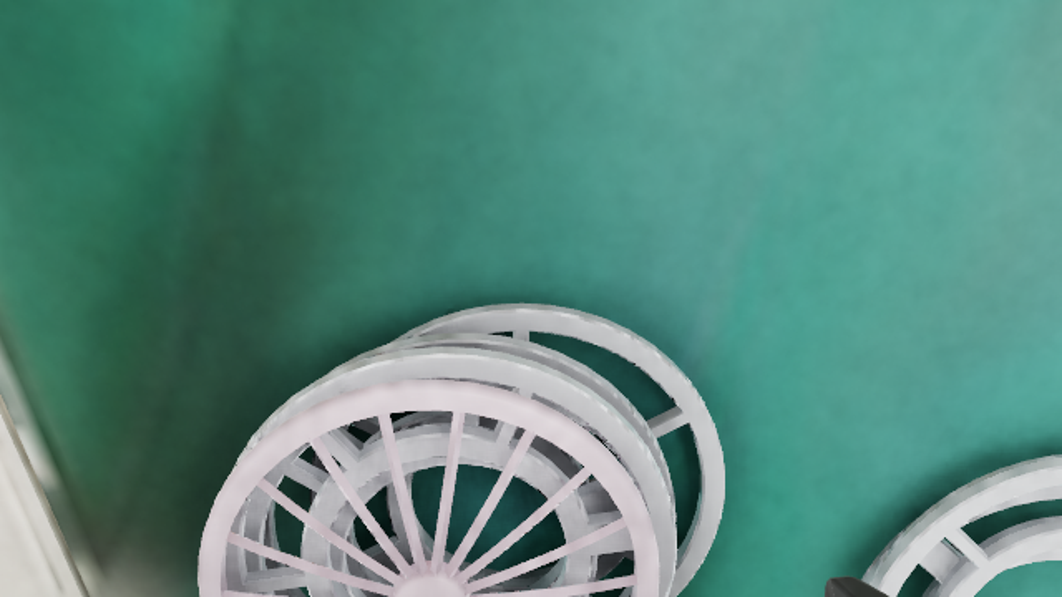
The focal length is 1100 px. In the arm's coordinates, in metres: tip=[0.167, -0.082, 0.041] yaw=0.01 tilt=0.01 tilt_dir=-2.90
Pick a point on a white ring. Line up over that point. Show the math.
White ring: at (711, 490)
Spot straight below the gripper: (477, 595)
Gap right in the image ~ 0.030 m
Gap up in the image ~ 0.001 m
Image right, in the arm's axes = (cos(yaw), sin(yaw)) = (cos(0.01), sin(0.01)) = (1.000, 0.010)
Image up, in the arm's axes = (-sin(yaw), cos(yaw)) = (-0.010, 1.000)
Move = gap right * image right + gap up * image up = 0.030 * (1.000, 0.010) + 0.001 * (-0.010, 1.000) = (0.030, 0.001) m
Target = tip + move = (0.167, -0.082) + (0.030, 0.001) = (0.197, -0.081) m
Distance to move = sqrt(0.030**2 + 0.001**2) = 0.030 m
Lined up to begin with (within 0.02 m)? 0.030 >= 0.02, so no
